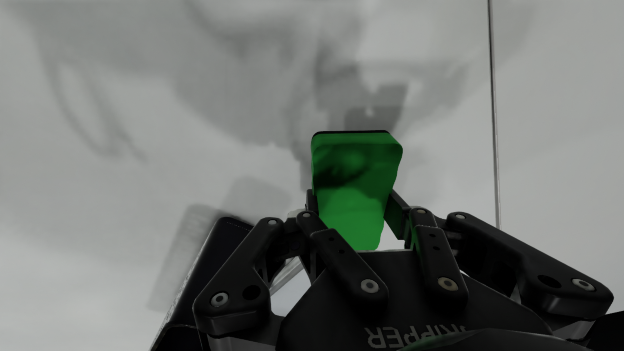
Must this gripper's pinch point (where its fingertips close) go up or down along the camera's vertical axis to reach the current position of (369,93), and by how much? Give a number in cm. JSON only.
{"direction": "up", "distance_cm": 8.5}

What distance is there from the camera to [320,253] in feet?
0.300

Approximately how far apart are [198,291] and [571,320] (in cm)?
21.3

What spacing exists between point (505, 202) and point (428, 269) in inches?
10.46

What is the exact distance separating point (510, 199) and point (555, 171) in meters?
0.049

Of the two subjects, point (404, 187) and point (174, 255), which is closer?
point (404, 187)

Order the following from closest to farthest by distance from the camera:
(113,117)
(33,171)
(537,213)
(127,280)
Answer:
(113,117) → (33,171) → (537,213) → (127,280)

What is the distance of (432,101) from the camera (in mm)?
187

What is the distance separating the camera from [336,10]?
0.148 m

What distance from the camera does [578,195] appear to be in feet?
0.858

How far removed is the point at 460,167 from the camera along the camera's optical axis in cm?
22.9

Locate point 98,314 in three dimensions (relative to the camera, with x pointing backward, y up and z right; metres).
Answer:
(-0.369, -0.232, -0.357)

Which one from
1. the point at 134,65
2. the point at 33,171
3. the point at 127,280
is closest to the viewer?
the point at 134,65

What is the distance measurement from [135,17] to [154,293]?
36.6 cm

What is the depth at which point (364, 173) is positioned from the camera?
0.467 ft

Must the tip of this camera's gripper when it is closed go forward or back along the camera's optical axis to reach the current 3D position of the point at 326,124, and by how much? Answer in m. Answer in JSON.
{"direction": "forward", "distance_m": 0.022}

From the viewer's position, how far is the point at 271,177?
0.224 meters

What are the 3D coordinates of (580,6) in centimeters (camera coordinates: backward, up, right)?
(-15.7, 12.0, 19.1)

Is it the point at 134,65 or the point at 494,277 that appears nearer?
the point at 494,277

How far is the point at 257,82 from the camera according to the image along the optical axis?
17.2cm

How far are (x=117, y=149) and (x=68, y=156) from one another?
0.151ft

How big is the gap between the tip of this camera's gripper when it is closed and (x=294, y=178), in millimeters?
73

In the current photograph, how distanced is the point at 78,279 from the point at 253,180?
0.312m

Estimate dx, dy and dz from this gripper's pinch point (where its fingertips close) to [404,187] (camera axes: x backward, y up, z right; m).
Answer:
(-0.069, 0.004, 0.074)

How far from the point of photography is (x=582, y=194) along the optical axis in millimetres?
260

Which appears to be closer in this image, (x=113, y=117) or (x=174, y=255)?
(x=113, y=117)

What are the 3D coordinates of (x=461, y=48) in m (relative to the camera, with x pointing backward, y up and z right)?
(-0.165, 0.095, 0.112)
